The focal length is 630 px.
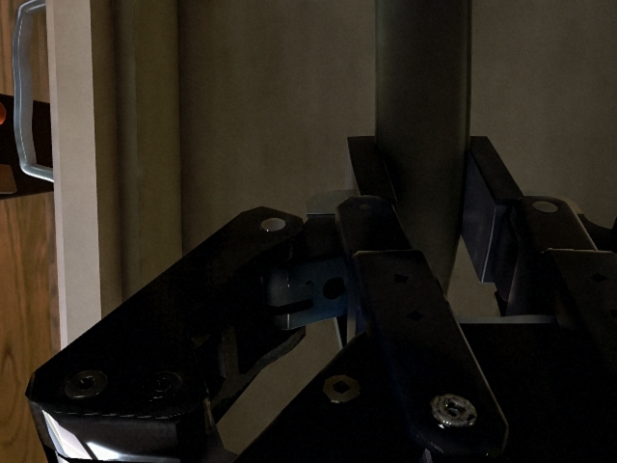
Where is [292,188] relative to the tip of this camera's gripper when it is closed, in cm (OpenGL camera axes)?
(-3.7, 0.7, -16.8)

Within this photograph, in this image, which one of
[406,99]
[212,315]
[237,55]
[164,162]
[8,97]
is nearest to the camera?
[212,315]

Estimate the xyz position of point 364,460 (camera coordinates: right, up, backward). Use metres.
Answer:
(0.007, -0.027, -0.075)

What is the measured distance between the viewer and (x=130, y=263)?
0.824ft

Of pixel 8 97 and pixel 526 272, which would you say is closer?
pixel 526 272

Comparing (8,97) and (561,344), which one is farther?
(8,97)

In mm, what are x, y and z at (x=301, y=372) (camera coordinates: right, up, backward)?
(-4, -78, -350)

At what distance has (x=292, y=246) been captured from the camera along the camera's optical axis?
0.115m

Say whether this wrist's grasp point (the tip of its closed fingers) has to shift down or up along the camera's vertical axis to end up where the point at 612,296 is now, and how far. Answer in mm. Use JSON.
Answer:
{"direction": "down", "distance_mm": 26}

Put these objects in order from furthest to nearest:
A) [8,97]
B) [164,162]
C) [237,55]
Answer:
[8,97], [237,55], [164,162]

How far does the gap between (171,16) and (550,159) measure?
209 mm

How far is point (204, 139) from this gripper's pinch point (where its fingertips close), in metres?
0.187

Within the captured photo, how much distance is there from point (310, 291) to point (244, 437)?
0.256 m

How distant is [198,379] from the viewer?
0.083 metres

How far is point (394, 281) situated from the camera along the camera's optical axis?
96mm

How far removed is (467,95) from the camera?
0.153 meters

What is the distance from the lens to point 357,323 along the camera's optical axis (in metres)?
0.104

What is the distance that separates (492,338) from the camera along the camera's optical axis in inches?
3.74

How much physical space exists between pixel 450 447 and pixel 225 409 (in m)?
0.053

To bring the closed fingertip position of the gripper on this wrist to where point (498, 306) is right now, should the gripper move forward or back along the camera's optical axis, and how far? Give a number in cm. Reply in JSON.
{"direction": "back", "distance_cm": 3.5}

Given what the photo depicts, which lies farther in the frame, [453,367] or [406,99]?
[406,99]

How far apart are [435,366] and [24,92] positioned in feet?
0.785

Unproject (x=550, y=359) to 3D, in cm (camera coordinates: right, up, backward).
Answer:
(3.5, -1.8, -9.1)

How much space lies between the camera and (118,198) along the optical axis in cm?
25.0

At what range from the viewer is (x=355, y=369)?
89 mm

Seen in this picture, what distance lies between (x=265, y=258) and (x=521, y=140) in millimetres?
261

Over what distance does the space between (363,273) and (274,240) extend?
0.073ft
